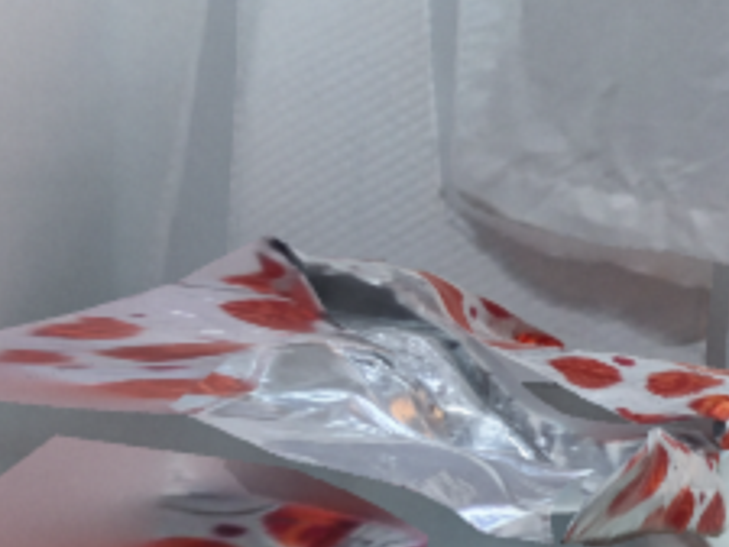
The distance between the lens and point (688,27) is 3.5 m.
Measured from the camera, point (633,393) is 3.2 m away.
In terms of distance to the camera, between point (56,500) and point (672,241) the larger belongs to point (672,241).
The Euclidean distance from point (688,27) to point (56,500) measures 0.8 m.
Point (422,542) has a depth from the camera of 2.9 m.
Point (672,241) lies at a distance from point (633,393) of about 0.4 m.
